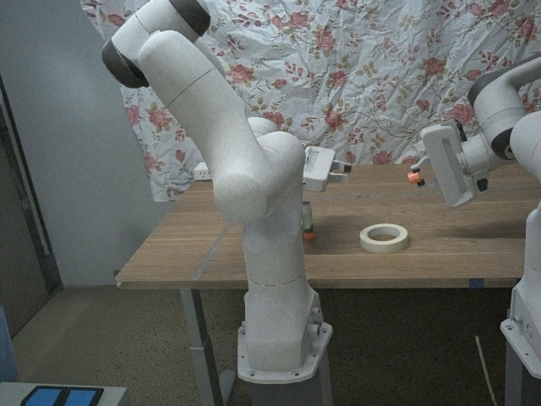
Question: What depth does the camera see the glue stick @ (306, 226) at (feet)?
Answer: about 5.2 ft

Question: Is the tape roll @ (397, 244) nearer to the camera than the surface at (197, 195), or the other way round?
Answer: the tape roll @ (397, 244)

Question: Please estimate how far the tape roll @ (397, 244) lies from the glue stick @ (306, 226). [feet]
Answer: about 0.8 ft

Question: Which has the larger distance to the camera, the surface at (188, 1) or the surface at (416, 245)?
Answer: the surface at (416, 245)

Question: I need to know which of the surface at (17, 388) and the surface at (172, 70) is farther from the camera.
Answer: the surface at (17, 388)

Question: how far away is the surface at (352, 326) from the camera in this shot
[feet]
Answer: about 8.9 ft

